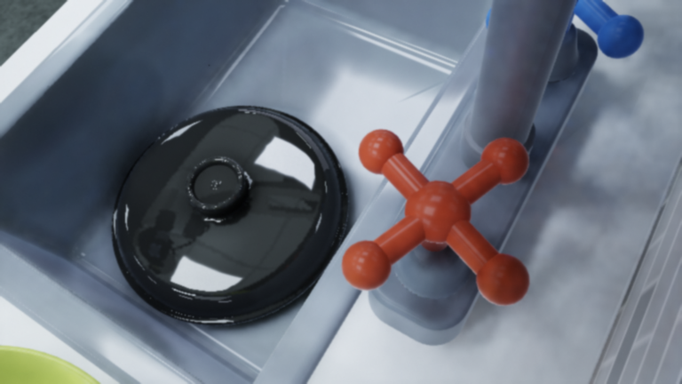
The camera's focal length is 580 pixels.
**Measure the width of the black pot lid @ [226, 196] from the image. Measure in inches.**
Just about 4.7 inches.

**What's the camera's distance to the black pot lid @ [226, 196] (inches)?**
Depth: 10.8 inches.

